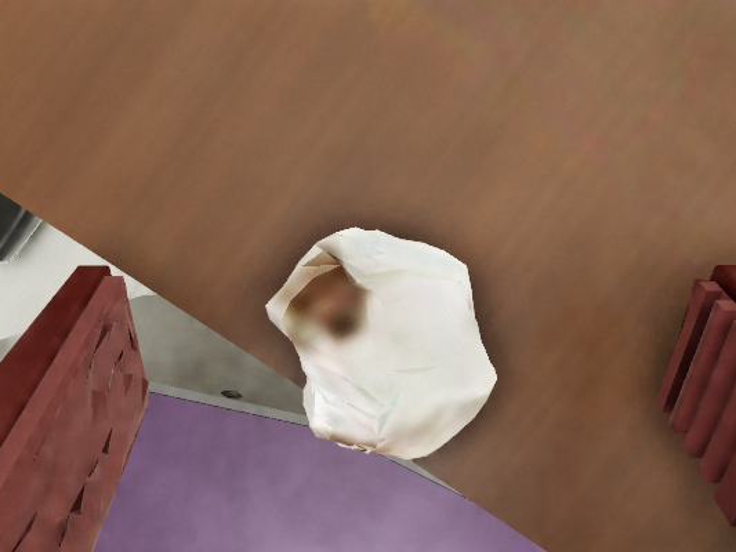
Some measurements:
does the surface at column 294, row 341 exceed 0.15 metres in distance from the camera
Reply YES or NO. NO
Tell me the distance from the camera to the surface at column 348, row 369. about 0.073 metres
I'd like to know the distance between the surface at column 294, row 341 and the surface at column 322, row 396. about 0.009 metres
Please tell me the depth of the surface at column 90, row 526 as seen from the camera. about 0.065 metres
